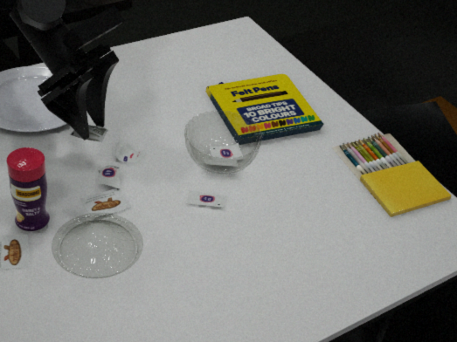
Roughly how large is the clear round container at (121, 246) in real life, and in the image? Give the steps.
Actual span ≈ 12.5 cm
Edges: (51, 245), (143, 245)
Span in the image = 143 - 51 = 92 px
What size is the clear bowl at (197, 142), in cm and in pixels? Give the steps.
Actual span ≈ 12.1 cm
Edges: (185, 142), (261, 142)
Span in the image = 261 - 185 = 76 px
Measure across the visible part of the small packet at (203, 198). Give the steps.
Actual span ≈ 6.0 cm
Edges: (187, 197), (226, 201)
Span in the image = √((226 - 187)² + (201 - 197)²) = 39 px
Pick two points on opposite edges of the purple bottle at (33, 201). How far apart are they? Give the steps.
Actual span ≈ 4.4 cm
Edges: (14, 203), (47, 200)
Span in the image = √((47 - 14)² + (203 - 200)²) = 33 px
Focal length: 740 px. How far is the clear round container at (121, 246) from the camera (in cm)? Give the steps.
Depth = focal length × actual span / span in the image = 740 × 12.5 / 92 = 100.5 cm
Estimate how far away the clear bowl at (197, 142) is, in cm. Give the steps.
Depth = focal length × actual span / span in the image = 740 × 12.1 / 76 = 117.8 cm
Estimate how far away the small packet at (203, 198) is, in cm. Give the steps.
Depth = focal length × actual span / span in the image = 740 × 6.0 / 39 = 113.8 cm
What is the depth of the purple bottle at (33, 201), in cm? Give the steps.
Depth = focal length × actual span / span in the image = 740 × 4.4 / 33 = 98.7 cm
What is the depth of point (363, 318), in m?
1.02
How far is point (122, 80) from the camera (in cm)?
136.2
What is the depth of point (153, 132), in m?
1.26
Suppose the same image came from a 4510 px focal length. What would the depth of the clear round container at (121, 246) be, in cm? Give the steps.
Depth = focal length × actual span / span in the image = 4510 × 12.5 / 92 = 612.8 cm
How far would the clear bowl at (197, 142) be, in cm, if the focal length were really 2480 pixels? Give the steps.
Depth = focal length × actual span / span in the image = 2480 × 12.1 / 76 = 394.8 cm
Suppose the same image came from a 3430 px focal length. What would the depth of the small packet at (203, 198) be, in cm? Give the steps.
Depth = focal length × actual span / span in the image = 3430 × 6.0 / 39 = 527.7 cm
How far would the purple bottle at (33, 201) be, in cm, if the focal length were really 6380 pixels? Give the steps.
Depth = focal length × actual span / span in the image = 6380 × 4.4 / 33 = 850.7 cm
